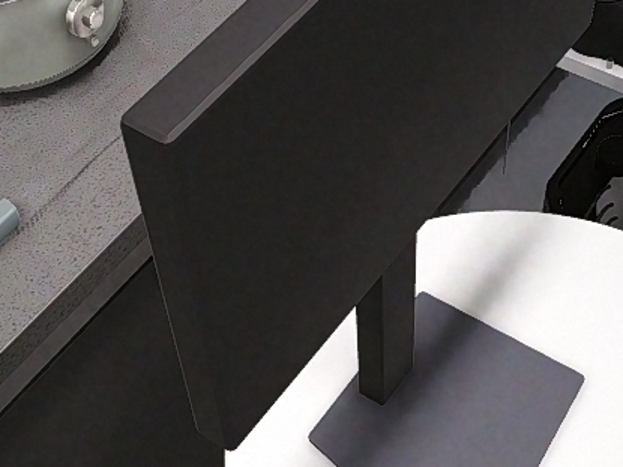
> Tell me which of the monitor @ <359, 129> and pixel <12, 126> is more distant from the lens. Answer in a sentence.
The farther one is pixel <12, 126>.
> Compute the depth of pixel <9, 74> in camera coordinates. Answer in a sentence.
I'd estimate 1.24 m.
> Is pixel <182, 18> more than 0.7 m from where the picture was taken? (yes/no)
yes
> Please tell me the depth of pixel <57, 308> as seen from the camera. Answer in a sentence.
I'd estimate 1.12 m.
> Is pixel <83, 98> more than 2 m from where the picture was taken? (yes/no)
no
